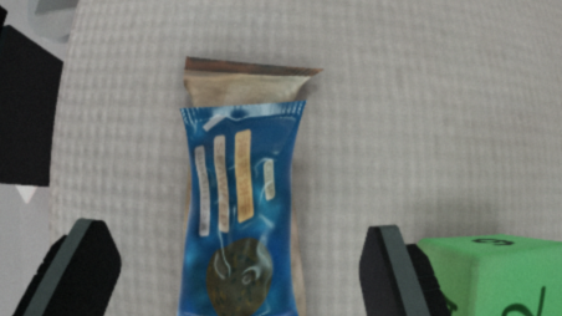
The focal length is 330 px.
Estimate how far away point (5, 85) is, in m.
0.23
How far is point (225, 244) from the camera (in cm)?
12.9
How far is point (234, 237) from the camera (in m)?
0.13
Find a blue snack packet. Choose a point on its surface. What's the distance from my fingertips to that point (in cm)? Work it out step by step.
Where the fingertips would meet: at (232, 245), depth ≈ 8.7 cm
Blue snack packet: at (249, 286), depth ≈ 12.4 cm
Ahead = object depth − fingertip depth = 12.4 − 8.7 = 3.7 cm
Right of the fingertips ≈ 0.1 cm
Down from the fingertips ≈ 3.2 cm
Total distance = √(ahead² + right² + down²) = √(3.7² + 0.1² + 3.2²) = 4.9 cm
